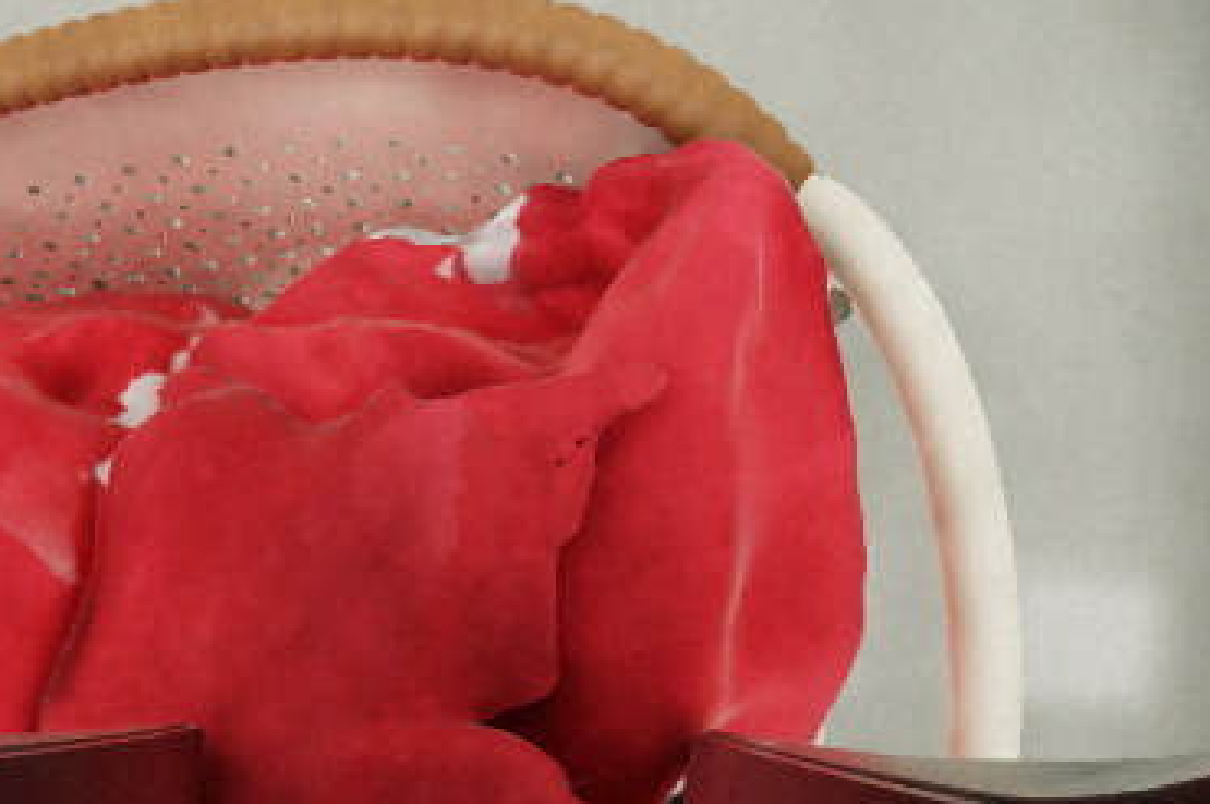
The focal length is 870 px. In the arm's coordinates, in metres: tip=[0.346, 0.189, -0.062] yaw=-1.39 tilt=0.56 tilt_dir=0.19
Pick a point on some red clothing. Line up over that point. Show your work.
Red clothing: pixel (557, 583)
Spot straight below the gripper: (448, 759)
Gap right in the picture ≈ 0.012 m
Gap up in the picture ≈ 0.022 m
Picture right, in the arm's axes = (cos(yaw), sin(yaw)) = (cos(-1.39), sin(-1.39)) = (0.180, -0.984)
Picture up, in the arm's axes = (-sin(yaw), cos(yaw)) = (0.984, 0.180)
Move = gap right * picture right + gap up * picture up = 0.012 * (0.180, -0.984) + 0.022 * (0.984, 0.180) = (0.024, -0.008) m
Target = tip + move = (0.346, 0.189) + (0.024, -0.008) = (0.370, 0.181) m
Distance to move = sqrt(0.024^2 + (-0.008)^2) = 0.025 m
Lined up already (within 0.02 m)? 0.025 >= 0.02, so no
